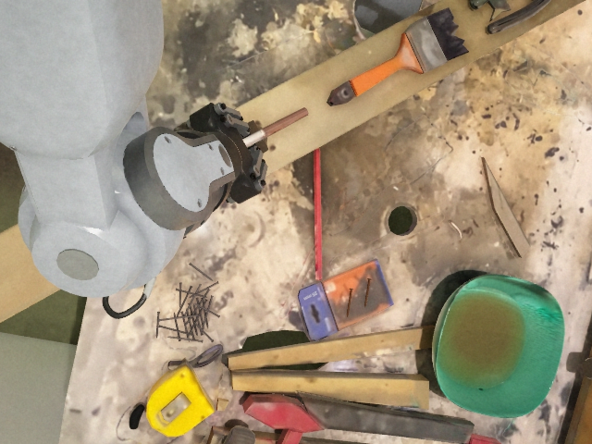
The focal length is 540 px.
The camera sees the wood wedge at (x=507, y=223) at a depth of 721 mm.
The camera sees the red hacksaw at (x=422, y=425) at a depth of 677 mm.
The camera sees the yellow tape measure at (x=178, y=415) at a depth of 605 mm.
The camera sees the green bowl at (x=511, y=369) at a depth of 717 mm.
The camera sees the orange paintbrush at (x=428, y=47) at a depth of 640 mm.
